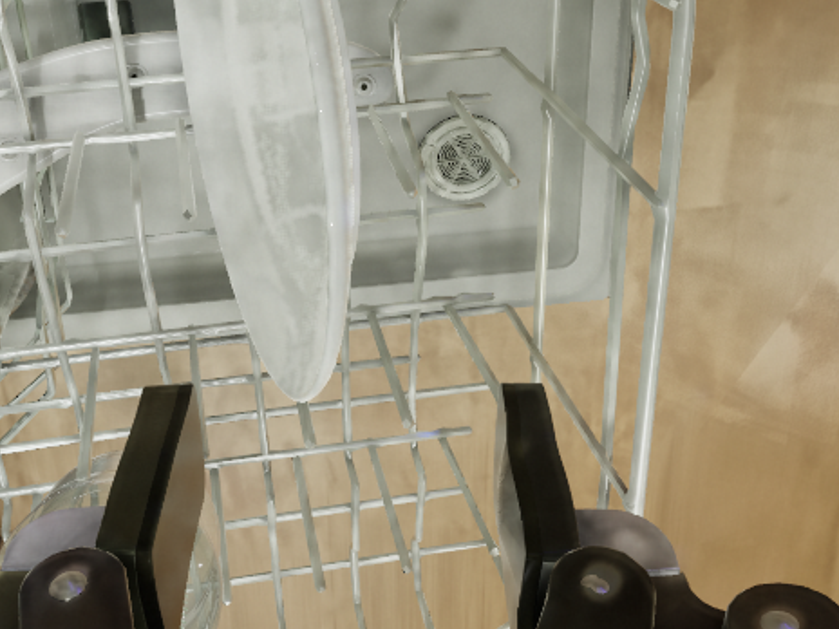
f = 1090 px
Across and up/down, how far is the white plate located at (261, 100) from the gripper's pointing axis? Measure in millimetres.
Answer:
left 34 millimetres, down 21 millimetres
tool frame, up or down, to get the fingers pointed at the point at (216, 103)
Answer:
down
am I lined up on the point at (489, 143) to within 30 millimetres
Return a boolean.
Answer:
false
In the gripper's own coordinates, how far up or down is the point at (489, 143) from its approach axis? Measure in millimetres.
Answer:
down 54 millimetres
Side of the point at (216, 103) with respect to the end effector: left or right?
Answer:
left
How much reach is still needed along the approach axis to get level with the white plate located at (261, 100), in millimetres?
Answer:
202 millimetres
